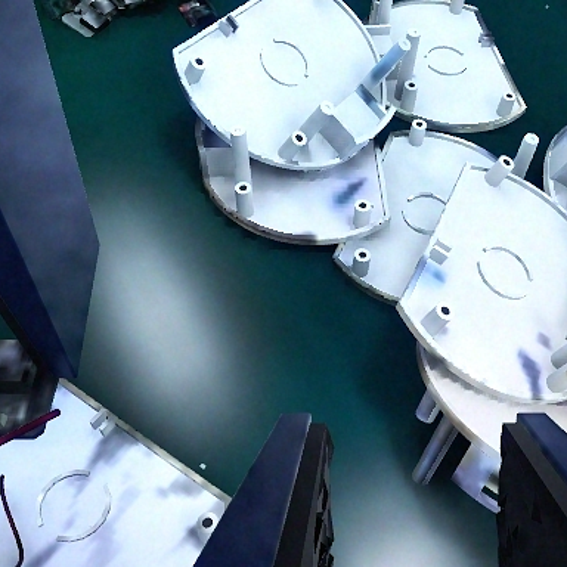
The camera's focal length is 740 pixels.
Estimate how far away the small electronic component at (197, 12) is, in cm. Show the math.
Physical span ≈ 1.5 cm
Edges: (183, 16), (215, 8)
Apparent span = √((215 - 183)² + (16 - 8)²) = 33 px
Depth = focal length × physical span / apparent span = 740 × 1.5 / 33 = 33.6 cm
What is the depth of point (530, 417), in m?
0.09
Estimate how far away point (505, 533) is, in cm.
8.8
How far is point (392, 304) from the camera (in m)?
0.25
